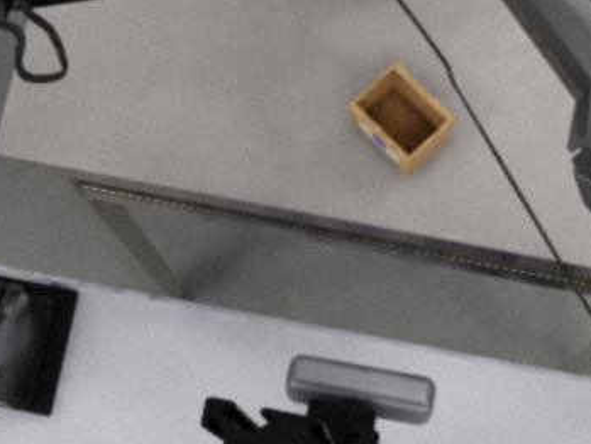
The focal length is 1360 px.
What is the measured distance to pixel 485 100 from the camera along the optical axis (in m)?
1.089

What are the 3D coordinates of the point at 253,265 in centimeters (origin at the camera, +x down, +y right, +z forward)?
(6.0, -6.0, 188.9)

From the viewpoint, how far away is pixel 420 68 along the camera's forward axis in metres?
1.098

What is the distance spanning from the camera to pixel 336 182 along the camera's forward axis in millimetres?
1081

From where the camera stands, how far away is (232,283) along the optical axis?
1885 millimetres

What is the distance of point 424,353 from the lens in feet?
3.583

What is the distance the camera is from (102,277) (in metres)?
1.898

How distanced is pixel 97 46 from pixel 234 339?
0.267 meters

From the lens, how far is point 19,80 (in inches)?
44.02

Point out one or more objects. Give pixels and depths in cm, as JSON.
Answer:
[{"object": "box", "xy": [398, 97], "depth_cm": 109.0}]

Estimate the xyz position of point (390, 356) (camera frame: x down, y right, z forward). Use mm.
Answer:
(108, 75, 1093)

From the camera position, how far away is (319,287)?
73.86 inches
